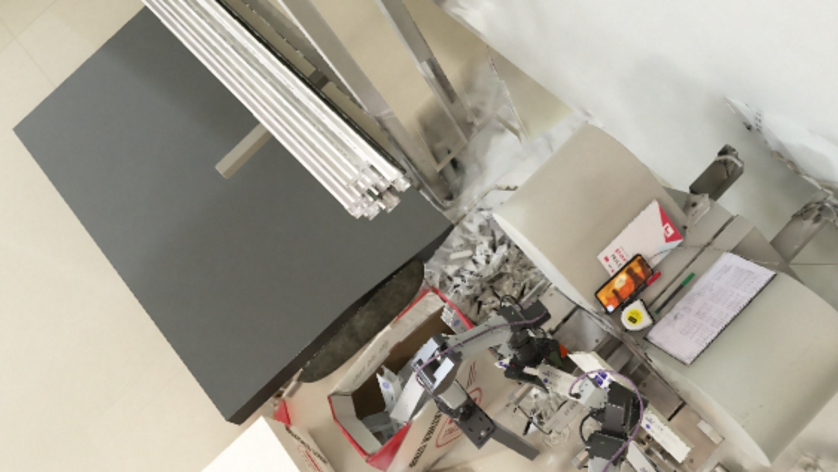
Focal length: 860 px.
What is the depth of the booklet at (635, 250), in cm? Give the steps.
Real size: about 21.1 cm
Edges: (610, 275), (669, 218)
Size in the image = sqrt((669 - 610)^2 + (275 - 218)^2) = 82 px
Distance = focal length * real size / size in the image = 860 * 21.1 / 82 = 221.3 cm
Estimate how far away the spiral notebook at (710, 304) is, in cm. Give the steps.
Real size: about 30.5 cm
Edges: (665, 352), (752, 262)
Size in the image = sqrt((752 - 665)^2 + (352 - 262)^2) = 125 px
Distance = focal length * real size / size in the image = 860 * 30.5 / 125 = 209.8 cm
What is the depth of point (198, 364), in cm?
362.6
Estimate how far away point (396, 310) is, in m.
3.514
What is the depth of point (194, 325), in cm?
370.6
